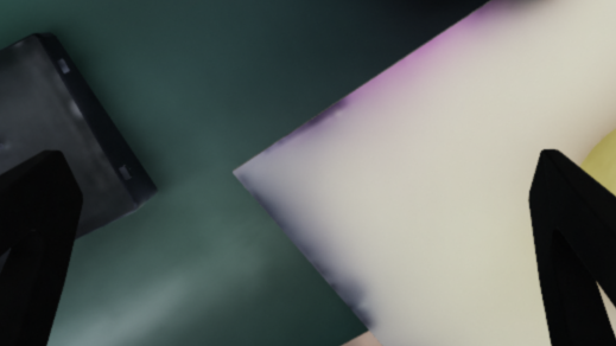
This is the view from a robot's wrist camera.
fingertip-to-spot at (450,55) lateral offset ... 3.7 centimeters to the right
the spot at (554,13) distance (gripper tips) ... 9.8 centimeters
gripper advance to level with the spot at (450,55) ... 6.4 centimeters
